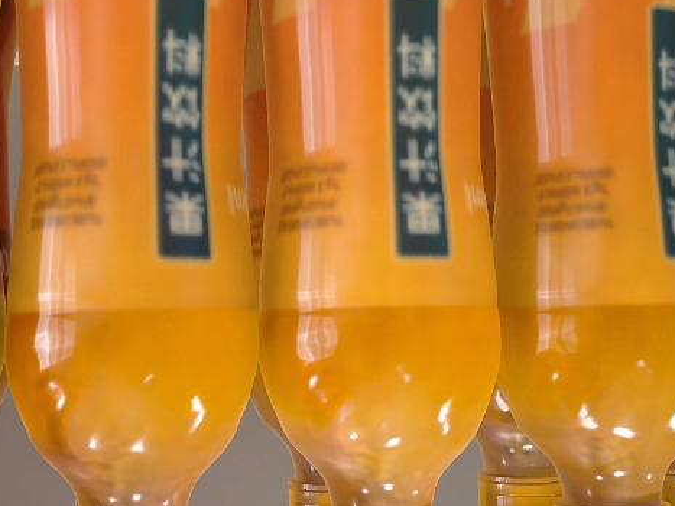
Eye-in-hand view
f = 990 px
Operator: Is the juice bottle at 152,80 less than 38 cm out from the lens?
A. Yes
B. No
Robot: A. Yes
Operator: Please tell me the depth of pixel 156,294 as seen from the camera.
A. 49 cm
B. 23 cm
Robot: B. 23 cm
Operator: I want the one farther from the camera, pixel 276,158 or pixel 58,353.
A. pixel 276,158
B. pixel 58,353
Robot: A. pixel 276,158
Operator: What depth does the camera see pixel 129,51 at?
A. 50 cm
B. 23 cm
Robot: B. 23 cm
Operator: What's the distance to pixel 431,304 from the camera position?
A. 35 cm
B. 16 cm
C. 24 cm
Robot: C. 24 cm
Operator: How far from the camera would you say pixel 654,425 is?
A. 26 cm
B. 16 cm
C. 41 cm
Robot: A. 26 cm
